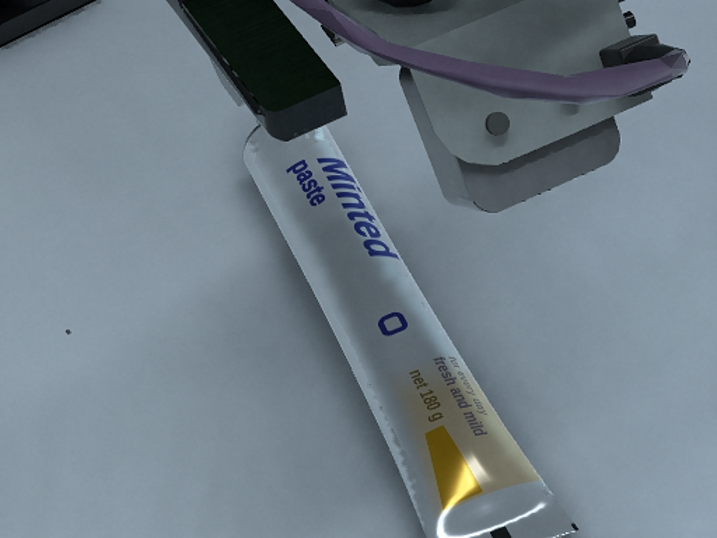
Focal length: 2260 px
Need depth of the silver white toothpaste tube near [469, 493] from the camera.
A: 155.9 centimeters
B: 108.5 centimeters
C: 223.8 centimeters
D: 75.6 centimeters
D: 75.6 centimeters
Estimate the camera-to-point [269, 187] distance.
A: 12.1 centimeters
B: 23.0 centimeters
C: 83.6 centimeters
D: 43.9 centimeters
C: 83.6 centimeters
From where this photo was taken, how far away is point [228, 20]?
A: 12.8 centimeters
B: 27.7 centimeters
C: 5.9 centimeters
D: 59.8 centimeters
D: 59.8 centimeters
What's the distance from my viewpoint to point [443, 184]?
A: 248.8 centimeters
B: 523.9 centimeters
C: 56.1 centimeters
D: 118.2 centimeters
C: 56.1 centimeters
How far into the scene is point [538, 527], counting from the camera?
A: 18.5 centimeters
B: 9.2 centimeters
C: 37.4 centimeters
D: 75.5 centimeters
D: 75.5 centimeters
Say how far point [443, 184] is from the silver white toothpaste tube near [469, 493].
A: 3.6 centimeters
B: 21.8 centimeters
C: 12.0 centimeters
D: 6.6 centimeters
B: 21.8 centimeters
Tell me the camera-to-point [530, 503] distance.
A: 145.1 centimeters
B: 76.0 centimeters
B: 76.0 centimeters
